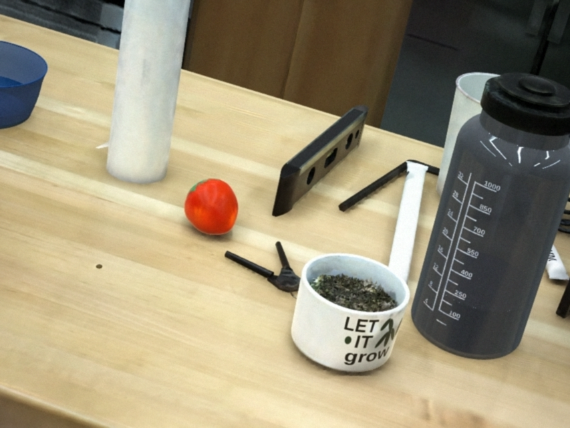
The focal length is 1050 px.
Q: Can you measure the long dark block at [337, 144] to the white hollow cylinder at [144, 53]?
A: approx. 0.232 m
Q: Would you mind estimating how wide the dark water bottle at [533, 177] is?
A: approx. 0.089 m
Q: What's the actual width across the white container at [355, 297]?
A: approx. 0.077 m
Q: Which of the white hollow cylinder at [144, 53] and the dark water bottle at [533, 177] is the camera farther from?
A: the white hollow cylinder
